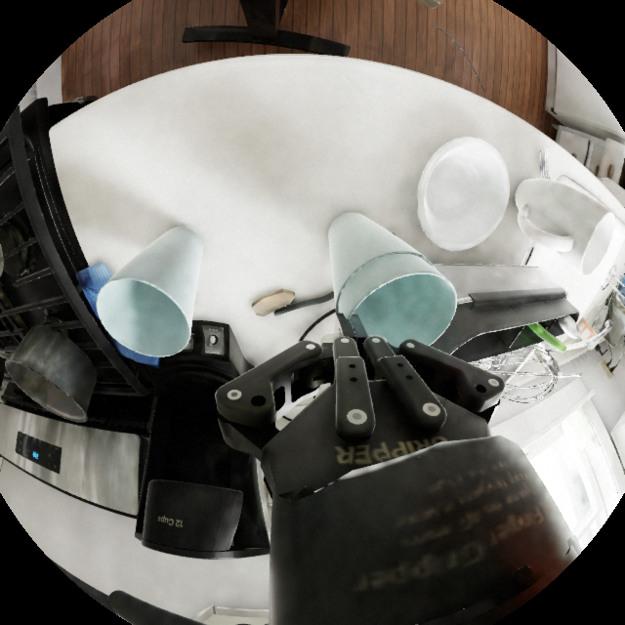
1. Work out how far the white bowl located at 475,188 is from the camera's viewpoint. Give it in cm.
Roughly 24.2 cm from the viewpoint.
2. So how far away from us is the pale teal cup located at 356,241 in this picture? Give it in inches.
About 7.5 in from the camera.
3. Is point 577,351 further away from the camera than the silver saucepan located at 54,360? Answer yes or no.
Yes.
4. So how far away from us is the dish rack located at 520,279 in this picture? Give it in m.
The camera is 0.243 m from the dish rack located at 520,279.
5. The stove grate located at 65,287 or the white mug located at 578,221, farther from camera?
Probably the stove grate.
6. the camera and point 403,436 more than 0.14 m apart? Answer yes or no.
No.
